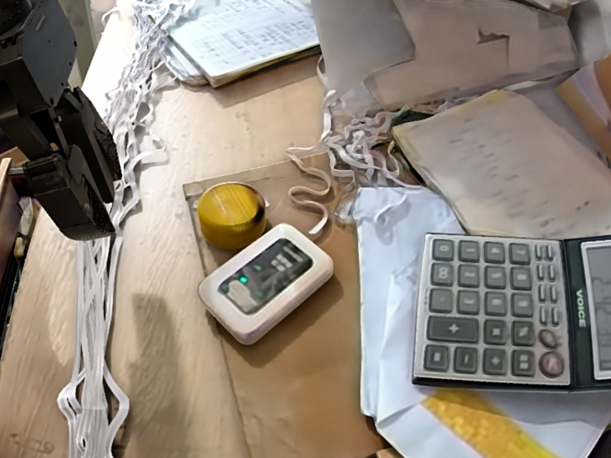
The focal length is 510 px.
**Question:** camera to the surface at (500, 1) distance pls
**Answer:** 0.489 meters.

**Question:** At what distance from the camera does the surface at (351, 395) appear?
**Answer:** 0.340 meters.

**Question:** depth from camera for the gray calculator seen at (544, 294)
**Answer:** 0.354 meters.

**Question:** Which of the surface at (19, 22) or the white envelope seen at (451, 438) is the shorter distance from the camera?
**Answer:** The surface at (19, 22).

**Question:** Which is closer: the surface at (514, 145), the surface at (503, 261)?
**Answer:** The surface at (503, 261).

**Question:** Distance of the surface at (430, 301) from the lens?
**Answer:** 0.367 meters.

